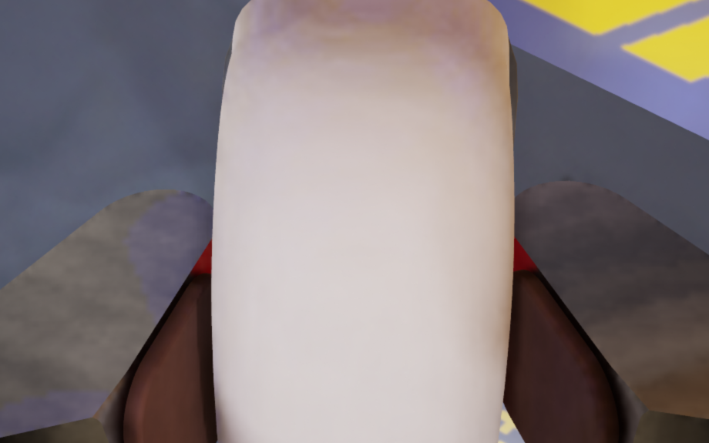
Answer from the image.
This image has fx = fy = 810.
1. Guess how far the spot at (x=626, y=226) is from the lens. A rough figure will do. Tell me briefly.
About 12 cm.
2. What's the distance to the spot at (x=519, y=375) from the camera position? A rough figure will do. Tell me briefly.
That's 13 cm.
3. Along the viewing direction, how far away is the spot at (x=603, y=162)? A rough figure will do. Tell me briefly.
I'd say 21 cm.
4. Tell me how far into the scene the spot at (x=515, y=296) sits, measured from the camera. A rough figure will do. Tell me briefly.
That's 12 cm.
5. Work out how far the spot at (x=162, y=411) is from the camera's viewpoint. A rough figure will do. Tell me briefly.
The depth is 11 cm.
